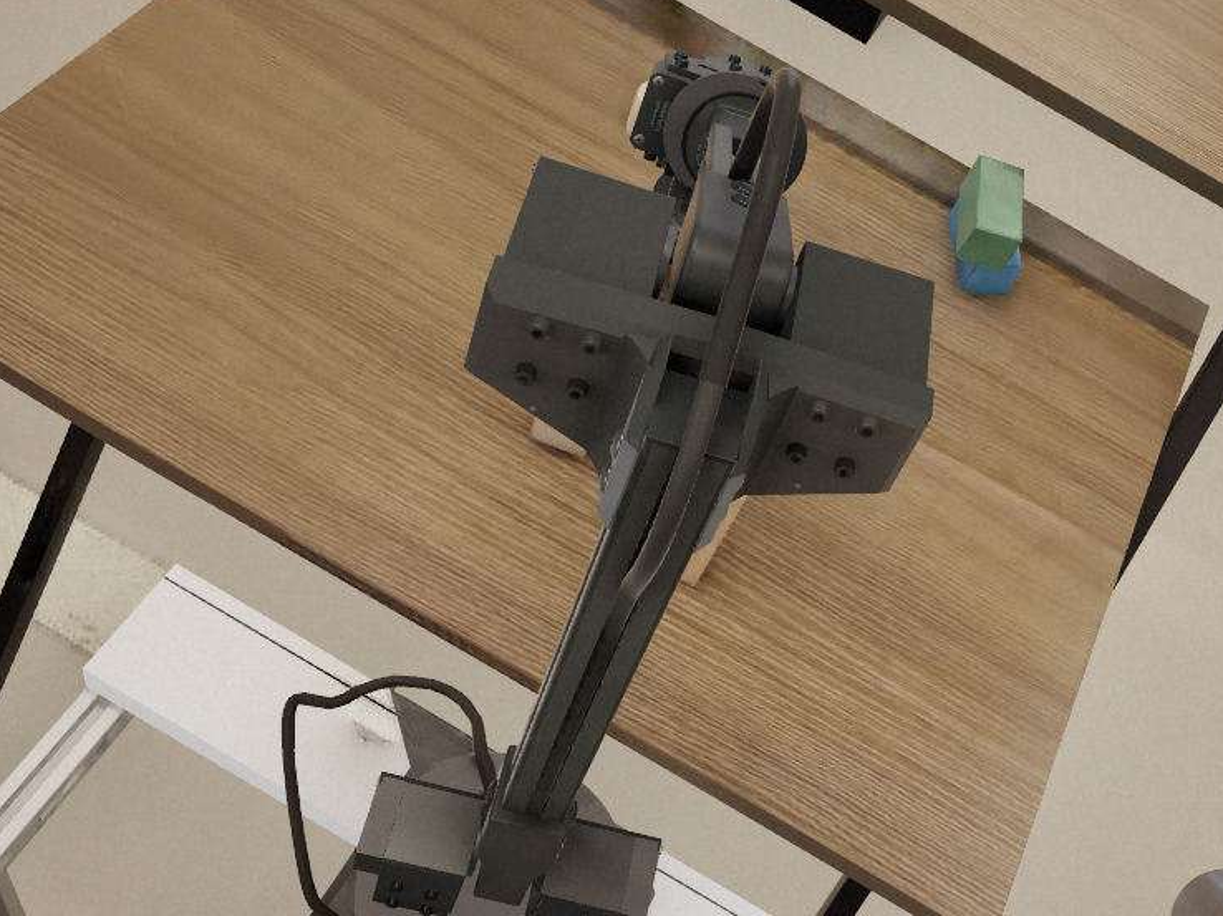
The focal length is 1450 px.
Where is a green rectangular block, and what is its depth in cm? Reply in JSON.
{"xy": [986, 209], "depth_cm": 85.0}
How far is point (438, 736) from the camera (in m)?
0.65
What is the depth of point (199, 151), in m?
0.77
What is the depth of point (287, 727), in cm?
54.3
